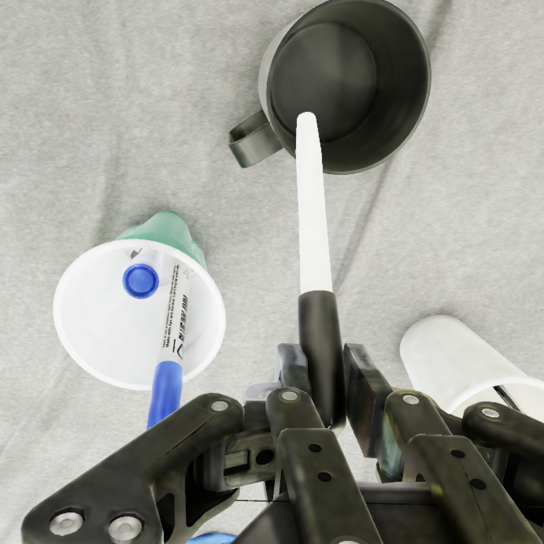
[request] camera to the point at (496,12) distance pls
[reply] 343 millimeters
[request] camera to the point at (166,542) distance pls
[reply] 98 millimeters
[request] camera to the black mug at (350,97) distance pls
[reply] 324 millimeters
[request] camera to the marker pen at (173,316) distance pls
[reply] 315 millimeters
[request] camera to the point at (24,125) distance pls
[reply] 340 millimeters
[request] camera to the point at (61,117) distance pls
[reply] 340 millimeters
